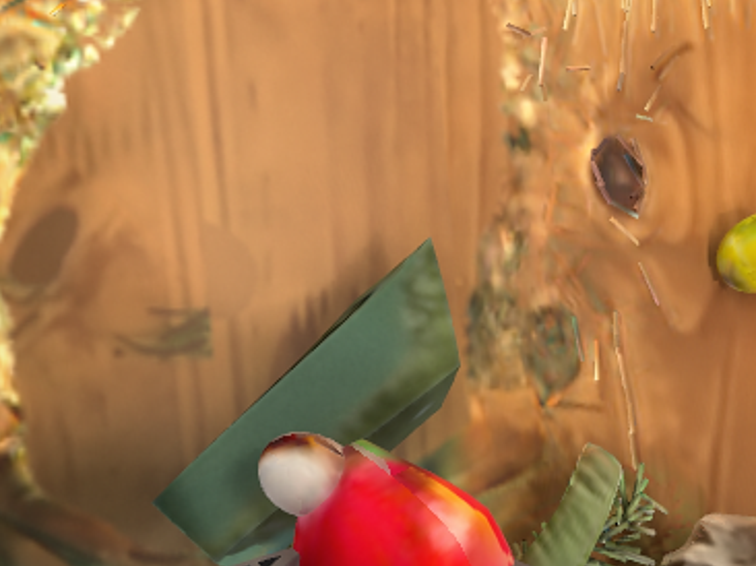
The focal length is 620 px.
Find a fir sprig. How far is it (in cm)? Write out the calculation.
Location: (571, 554)
Endpoints: (562, 498), (654, 565)
Size in the image = √((654 - 562)² + (565 - 498)²) = 114 px
Physical size ≈ 3.1 cm
Distance from the camera = focal length × physical size / size in the image = 620 × 3.1 / 114 = 16.9 cm
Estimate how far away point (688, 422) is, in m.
0.203
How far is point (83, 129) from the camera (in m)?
0.156
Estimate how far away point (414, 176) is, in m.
0.178
